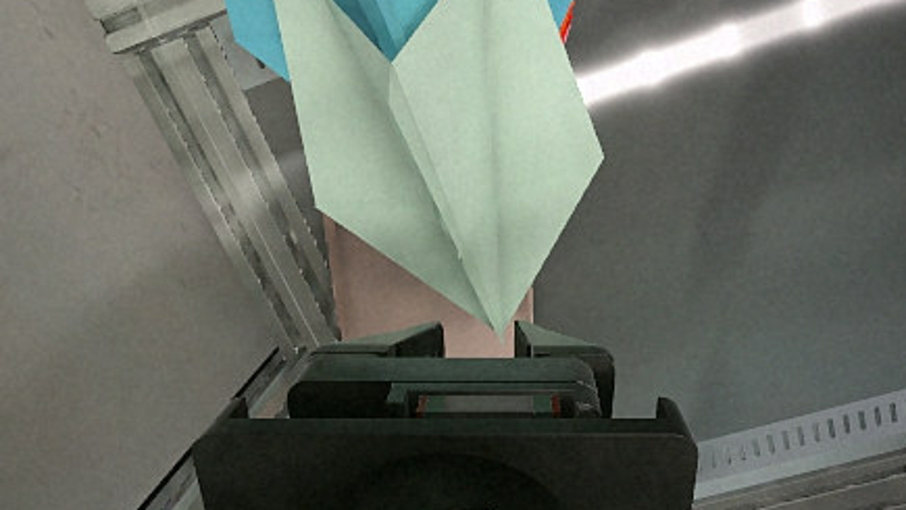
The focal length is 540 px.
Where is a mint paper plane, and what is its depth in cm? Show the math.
Position in the image: (475, 115)
Edge pixels: (310, 178), (591, 119)
Size in the image = √((591 − 310)² + (178 − 119)²) = 287 px
Actual size ≈ 13.2 cm
Distance from the camera = focal length × actual size / size in the image = 540 × 13.2 / 287 = 24.8 cm
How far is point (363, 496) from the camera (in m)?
0.103
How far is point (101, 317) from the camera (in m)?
0.263
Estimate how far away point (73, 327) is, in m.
0.248
